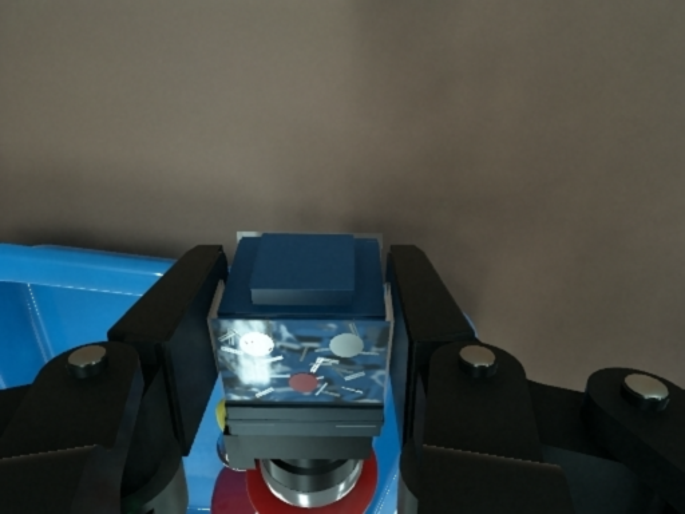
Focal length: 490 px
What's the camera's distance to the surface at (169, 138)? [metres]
About 0.213 meters

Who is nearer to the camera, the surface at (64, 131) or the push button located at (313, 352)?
The push button located at (313, 352)

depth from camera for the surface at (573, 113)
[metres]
About 0.204 meters

